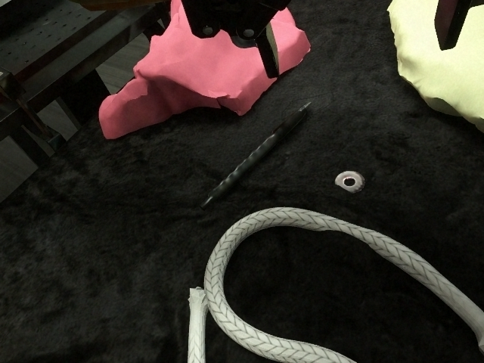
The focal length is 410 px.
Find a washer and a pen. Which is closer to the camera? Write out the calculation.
Washer: pixel (352, 175), depth ≈ 32.2 cm
Pen: pixel (289, 123), depth ≈ 36.4 cm
Depths: 32.2 < 36.4
Closer: washer
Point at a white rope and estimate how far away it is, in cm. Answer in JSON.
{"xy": [265, 217], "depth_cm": 30.2}
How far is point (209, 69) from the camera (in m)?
0.38
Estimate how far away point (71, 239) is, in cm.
34.8
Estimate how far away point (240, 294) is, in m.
0.28
